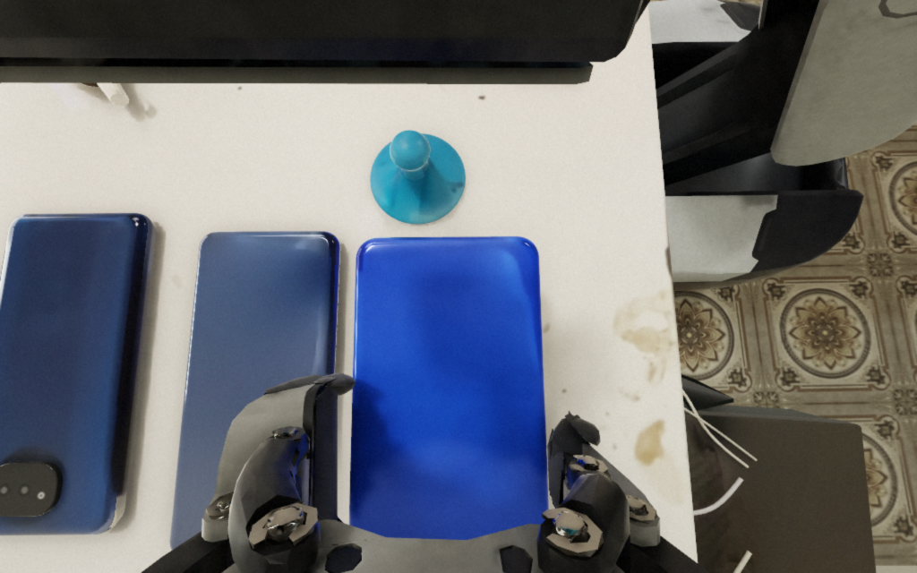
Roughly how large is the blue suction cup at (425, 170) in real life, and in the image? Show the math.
Real size ~ 5.6 cm
Edge pixels: (384, 212), (451, 145)
Size in pixels = sqrt((451 - 384)**2 + (212 - 145)**2) = 95 px
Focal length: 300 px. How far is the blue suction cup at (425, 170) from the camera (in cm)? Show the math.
Distance = focal length * real size / size in pixels = 300 * 5.6 / 95 = 17.7 cm
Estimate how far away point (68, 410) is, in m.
0.154
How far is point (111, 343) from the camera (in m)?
0.158
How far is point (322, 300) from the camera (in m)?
0.161
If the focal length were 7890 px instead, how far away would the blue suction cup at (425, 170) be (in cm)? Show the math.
Distance = focal length * real size / size in pixels = 7890 * 5.6 / 95 = 465.1 cm
